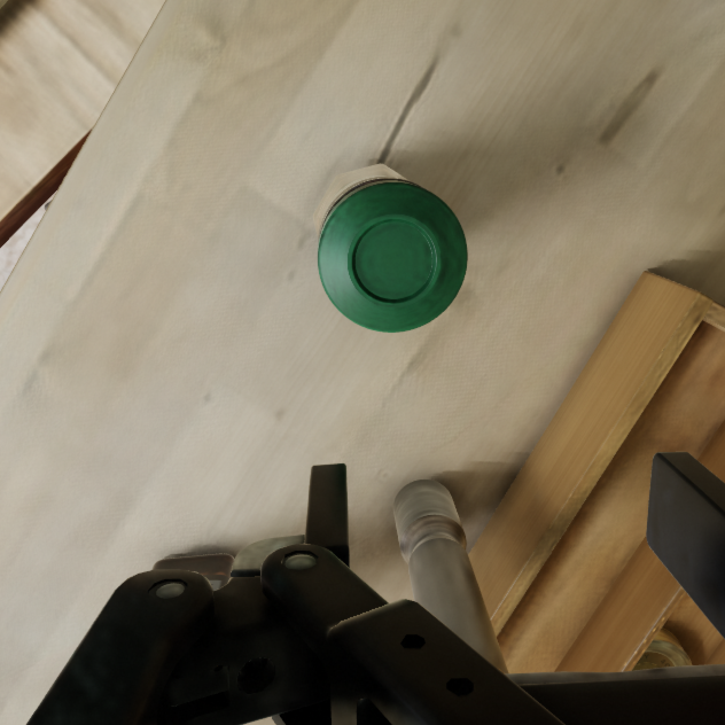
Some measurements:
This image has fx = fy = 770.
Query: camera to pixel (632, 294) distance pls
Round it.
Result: 33 cm
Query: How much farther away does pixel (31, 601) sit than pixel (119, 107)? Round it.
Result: 6 cm
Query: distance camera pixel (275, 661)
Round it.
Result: 11 cm
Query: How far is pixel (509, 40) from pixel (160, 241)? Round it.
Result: 16 cm
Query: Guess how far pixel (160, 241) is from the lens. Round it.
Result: 32 cm
